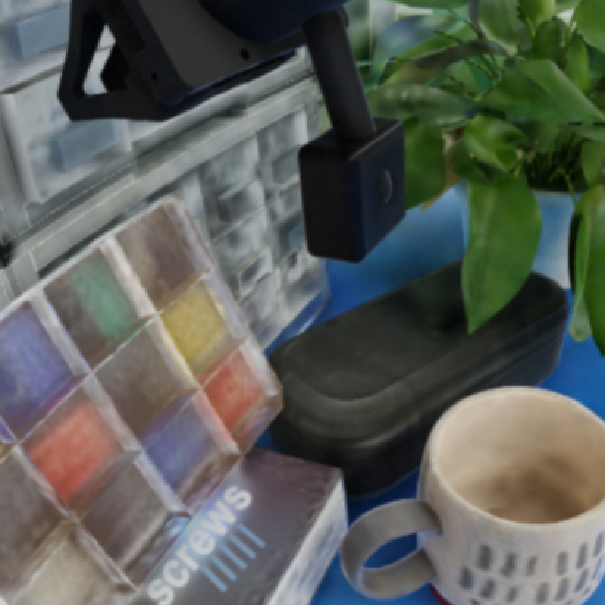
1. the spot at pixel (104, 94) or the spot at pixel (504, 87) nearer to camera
Going with the spot at pixel (104, 94).
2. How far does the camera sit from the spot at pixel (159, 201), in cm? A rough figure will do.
33 cm from the camera.
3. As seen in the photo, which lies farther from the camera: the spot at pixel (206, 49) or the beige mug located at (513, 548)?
My answer is the beige mug located at (513, 548).
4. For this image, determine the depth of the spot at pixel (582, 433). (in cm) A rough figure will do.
Its depth is about 31 cm.
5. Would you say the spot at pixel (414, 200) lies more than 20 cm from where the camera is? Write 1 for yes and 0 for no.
1
